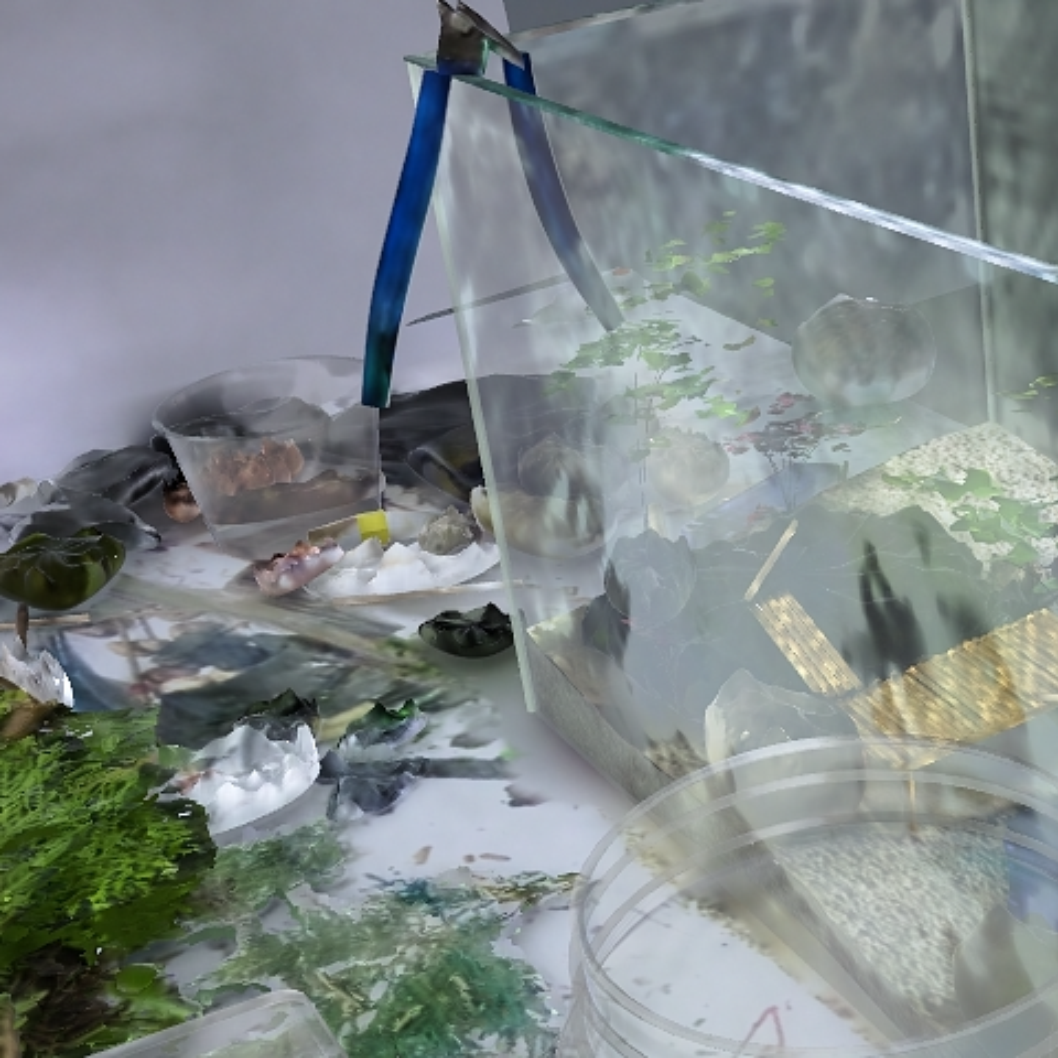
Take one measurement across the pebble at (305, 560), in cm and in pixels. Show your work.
Physical size ≈ 4.0 cm
Endpoints: (260, 585), (335, 544)
Apparent size = sqrt((335 - 260)^2 + (585 - 544)^2) = 85 px
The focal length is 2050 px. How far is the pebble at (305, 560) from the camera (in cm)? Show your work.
Distance from the camera = focal length * physical size / apparent size = 2050 * 4.0 / 85 = 96.5 cm
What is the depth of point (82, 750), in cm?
74.8
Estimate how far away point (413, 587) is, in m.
0.96
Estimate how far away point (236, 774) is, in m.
0.80
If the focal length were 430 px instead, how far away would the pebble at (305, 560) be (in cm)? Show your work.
Distance from the camera = focal length * physical size / apparent size = 430 * 4.0 / 85 = 20.2 cm
